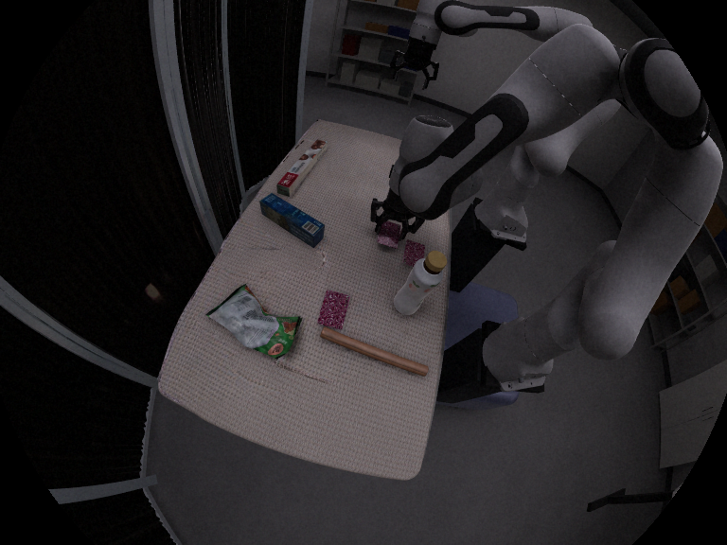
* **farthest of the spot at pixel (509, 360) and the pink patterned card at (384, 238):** pink patterned card at (384, 238)
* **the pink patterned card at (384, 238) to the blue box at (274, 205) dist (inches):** 12.1
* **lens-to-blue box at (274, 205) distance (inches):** 25.7
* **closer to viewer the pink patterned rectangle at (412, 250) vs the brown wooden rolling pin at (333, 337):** brown wooden rolling pin
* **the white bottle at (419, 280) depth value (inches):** 19.0
